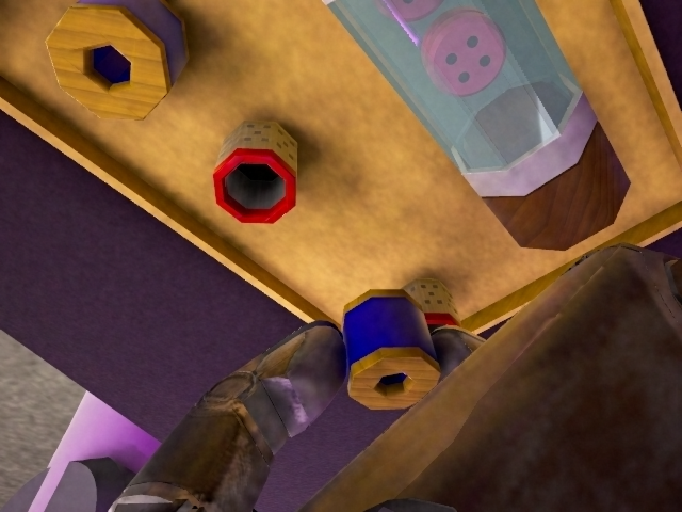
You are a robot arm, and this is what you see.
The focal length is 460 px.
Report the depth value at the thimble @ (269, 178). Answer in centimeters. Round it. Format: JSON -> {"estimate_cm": 13}
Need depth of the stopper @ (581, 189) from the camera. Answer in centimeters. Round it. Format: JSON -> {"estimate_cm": 10}
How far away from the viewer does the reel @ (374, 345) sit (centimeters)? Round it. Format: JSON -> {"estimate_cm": 11}
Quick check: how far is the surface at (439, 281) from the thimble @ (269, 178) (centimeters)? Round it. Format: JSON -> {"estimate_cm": 7}
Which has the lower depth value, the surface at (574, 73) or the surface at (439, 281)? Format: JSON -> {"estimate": "surface at (574, 73)"}
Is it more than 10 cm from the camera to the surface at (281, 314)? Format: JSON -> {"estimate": true}
